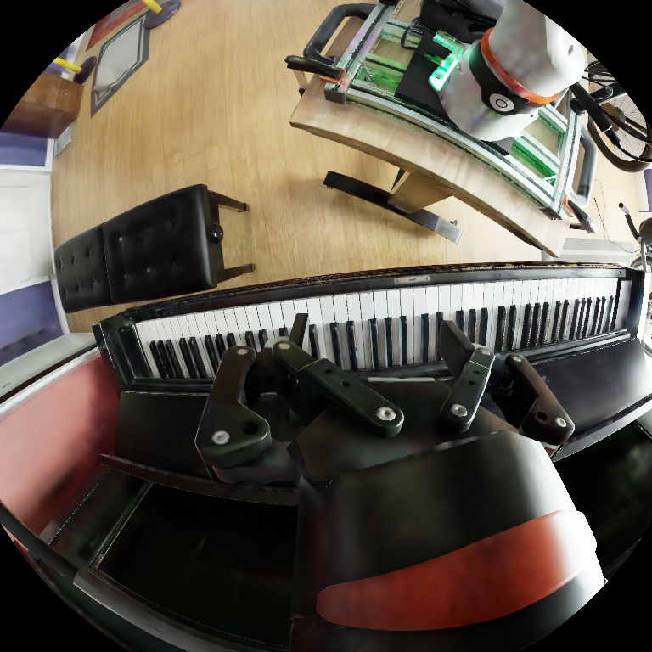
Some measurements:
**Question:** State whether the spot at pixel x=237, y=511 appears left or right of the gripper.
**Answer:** left

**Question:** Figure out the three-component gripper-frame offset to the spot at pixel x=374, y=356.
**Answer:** right: 5.5 centimeters, down: 18.6 centimeters, forward: 24.2 centimeters

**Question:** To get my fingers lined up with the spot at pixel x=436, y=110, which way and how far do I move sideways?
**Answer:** right: 14.4 centimeters

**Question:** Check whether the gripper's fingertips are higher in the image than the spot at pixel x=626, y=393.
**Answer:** yes

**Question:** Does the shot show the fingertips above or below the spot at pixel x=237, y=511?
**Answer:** above

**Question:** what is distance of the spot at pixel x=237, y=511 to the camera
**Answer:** 37.2 centimeters

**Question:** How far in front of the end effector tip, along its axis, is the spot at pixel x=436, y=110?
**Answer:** 26.5 centimeters

